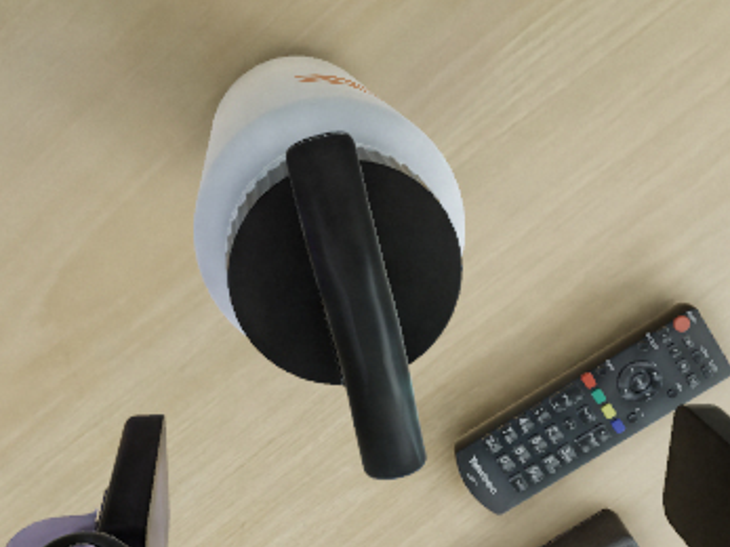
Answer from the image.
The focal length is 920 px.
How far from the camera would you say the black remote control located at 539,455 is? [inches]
21.1 in

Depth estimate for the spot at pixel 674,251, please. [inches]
21.2 in

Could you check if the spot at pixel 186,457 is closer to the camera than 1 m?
Yes

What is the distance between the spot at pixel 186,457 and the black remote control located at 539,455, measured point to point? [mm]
201 mm

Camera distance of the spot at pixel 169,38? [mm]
464 mm

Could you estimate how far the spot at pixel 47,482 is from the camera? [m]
0.528 m

